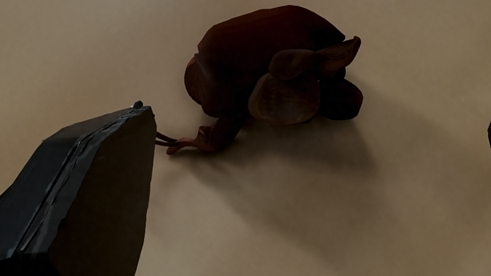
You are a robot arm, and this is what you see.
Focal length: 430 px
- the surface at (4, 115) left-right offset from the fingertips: 16.7 cm to the left
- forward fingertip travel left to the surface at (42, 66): 14.3 cm
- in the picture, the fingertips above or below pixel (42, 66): below
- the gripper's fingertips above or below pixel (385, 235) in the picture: above
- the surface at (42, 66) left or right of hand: left
